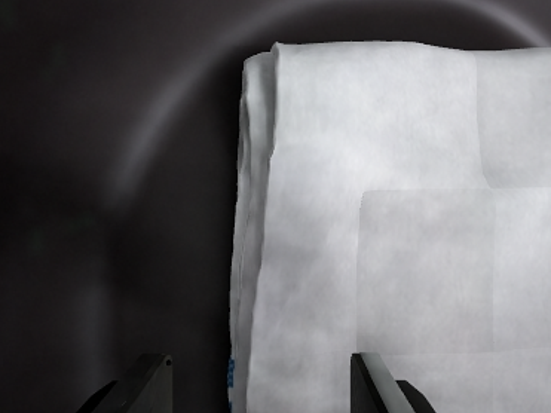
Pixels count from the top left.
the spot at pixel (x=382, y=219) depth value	3.5 in
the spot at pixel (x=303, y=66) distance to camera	3.0 in
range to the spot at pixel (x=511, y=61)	3.5 in
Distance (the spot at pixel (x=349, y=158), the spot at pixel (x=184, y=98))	2.3 in
